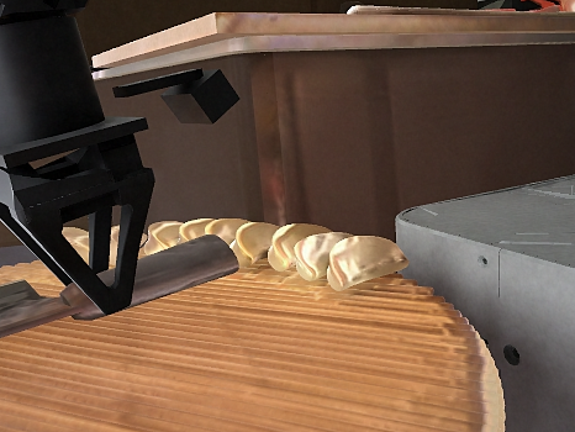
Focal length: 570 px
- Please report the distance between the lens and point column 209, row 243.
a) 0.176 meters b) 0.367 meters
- b
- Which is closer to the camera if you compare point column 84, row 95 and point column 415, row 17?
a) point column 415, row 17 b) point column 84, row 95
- b
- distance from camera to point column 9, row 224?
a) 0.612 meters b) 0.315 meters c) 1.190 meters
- b
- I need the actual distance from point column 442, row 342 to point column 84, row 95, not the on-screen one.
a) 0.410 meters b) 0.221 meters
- b
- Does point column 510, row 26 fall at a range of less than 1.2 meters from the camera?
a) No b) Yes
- b
